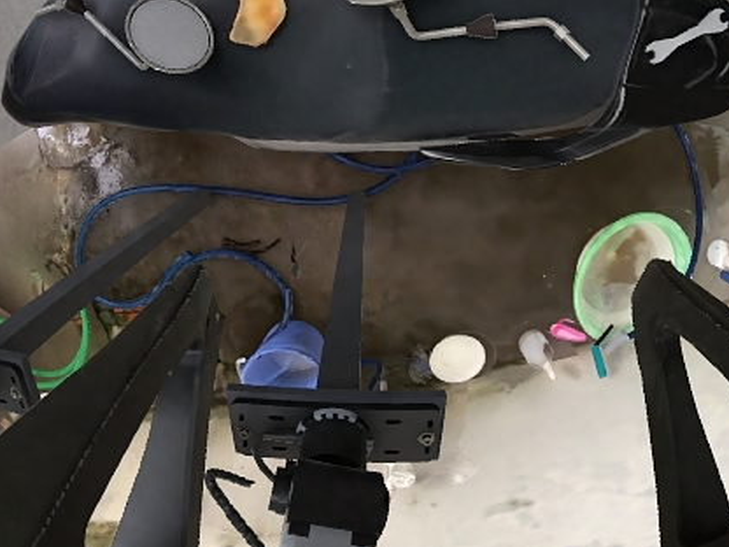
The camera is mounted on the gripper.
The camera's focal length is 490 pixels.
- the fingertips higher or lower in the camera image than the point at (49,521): higher
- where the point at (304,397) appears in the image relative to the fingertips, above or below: below
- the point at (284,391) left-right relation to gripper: left
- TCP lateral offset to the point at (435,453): 0.058 meters to the right
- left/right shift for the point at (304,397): 0.069 meters to the left
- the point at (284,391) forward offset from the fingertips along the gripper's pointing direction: 0.152 meters
